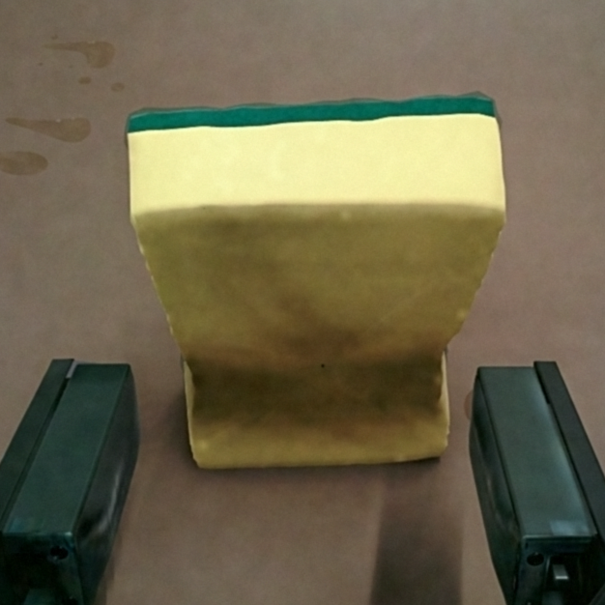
[INFO] nearer to lens (the spot at column 428, row 357 / the spot at column 505, row 94): The spot at column 428, row 357.
[INFO] how much farther the spot at column 375, row 27 is than the spot at column 33, row 271: 9 cm.
[INFO] the spot at column 359, row 356 camera distance: 19 cm.
[INFO] the spot at column 433, row 140 z-depth: 16 cm.
[INFO] the spot at column 359, row 356–the spot at column 375, row 27 distance: 21 cm.
[INFO] the spot at column 433, row 140 to the spot at column 33, row 271 dist: 15 cm.
[INFO] the spot at column 278, row 43 z-depth: 35 cm.
